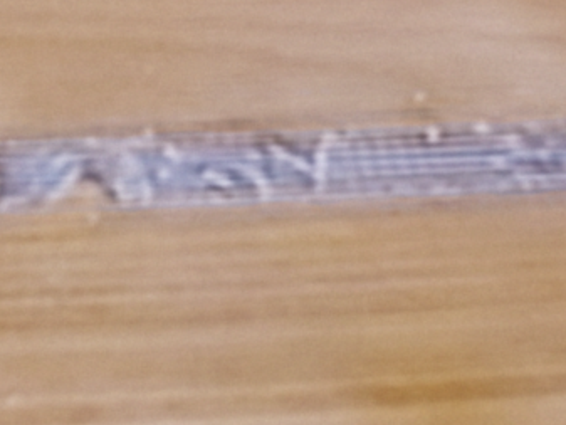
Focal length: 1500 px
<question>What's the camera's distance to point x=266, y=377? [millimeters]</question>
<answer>293 millimeters</answer>
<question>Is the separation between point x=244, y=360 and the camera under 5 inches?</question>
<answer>no</answer>
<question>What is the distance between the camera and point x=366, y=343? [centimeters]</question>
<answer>30.0 centimeters</answer>
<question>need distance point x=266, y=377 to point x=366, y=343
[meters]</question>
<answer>0.022 meters</answer>
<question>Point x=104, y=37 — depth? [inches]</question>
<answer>13.8 inches</answer>
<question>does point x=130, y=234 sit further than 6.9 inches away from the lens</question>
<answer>yes</answer>
